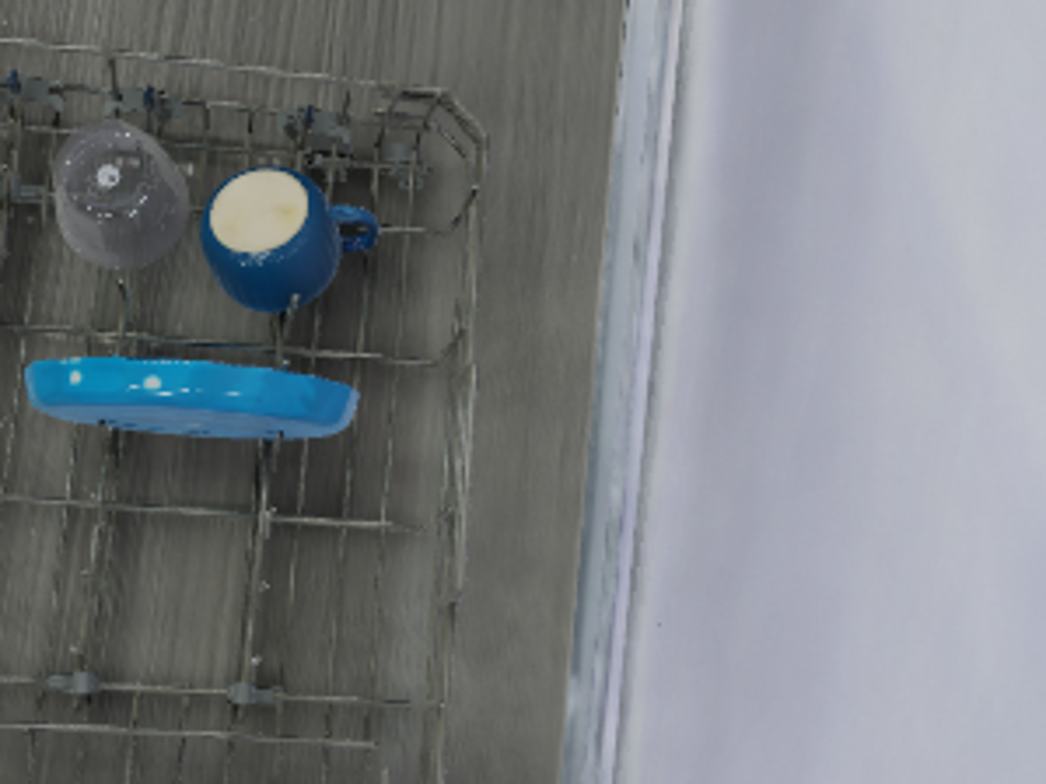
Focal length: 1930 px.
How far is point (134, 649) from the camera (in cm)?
122.8
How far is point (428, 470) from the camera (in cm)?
129.5
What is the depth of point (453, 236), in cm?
134.5
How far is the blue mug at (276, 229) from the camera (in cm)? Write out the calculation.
Actual span ≈ 9.2 cm
Opposite edges: (229, 178), (328, 284)
Span in pixels = √((328 - 229)² + (284 - 178)²) = 145 px
Depth = focal length · actual span / span in pixels = 1930 · 9.2 / 145 = 122.5 cm
